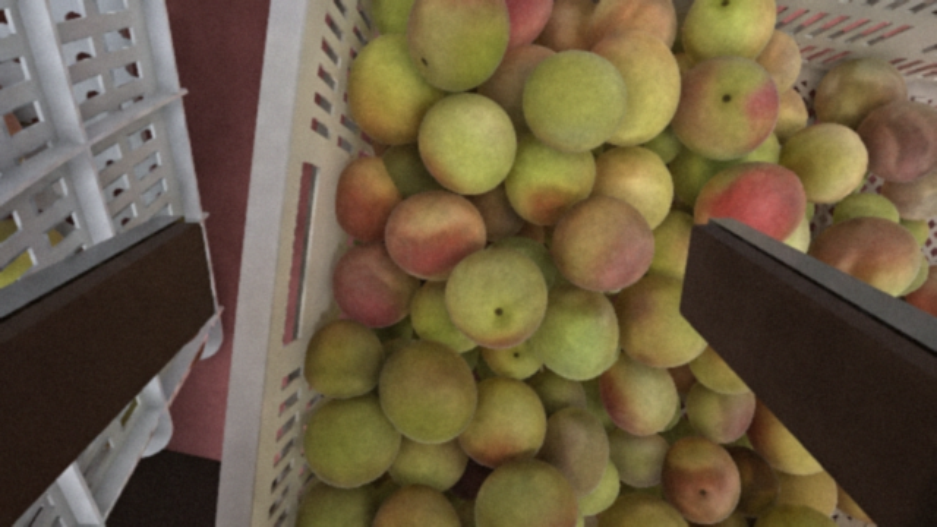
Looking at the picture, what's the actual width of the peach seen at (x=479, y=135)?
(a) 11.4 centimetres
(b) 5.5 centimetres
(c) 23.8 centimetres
(b)
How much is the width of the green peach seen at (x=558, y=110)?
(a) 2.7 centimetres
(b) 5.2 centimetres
(b)
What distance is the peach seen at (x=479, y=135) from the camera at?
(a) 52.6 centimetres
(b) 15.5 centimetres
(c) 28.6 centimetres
(c)
